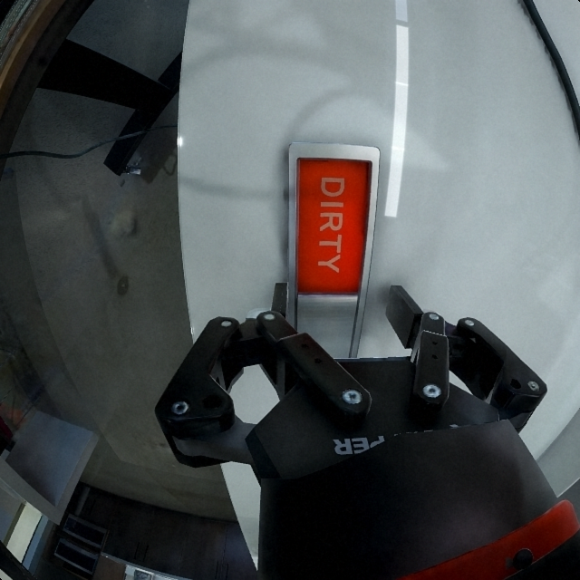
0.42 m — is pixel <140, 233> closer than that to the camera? Nope
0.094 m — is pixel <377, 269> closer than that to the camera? Nope
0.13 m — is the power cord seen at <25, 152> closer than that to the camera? Nope
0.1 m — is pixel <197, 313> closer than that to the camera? Nope
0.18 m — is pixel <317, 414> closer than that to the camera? Yep
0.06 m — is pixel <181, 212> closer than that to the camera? Nope
